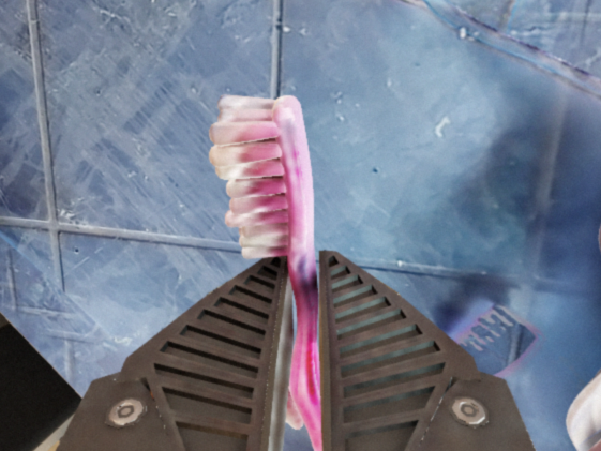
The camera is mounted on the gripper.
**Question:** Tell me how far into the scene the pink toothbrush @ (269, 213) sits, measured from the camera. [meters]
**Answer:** Around 0.09 m.

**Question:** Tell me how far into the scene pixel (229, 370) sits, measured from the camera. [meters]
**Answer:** Around 0.08 m.

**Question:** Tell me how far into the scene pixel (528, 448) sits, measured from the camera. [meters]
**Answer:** Around 0.06 m.

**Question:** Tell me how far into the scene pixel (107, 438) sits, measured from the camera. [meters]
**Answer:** Around 0.06 m.

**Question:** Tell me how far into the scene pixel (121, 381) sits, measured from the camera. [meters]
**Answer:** Around 0.07 m.

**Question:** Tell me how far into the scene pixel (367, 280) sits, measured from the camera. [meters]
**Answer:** Around 0.10 m.

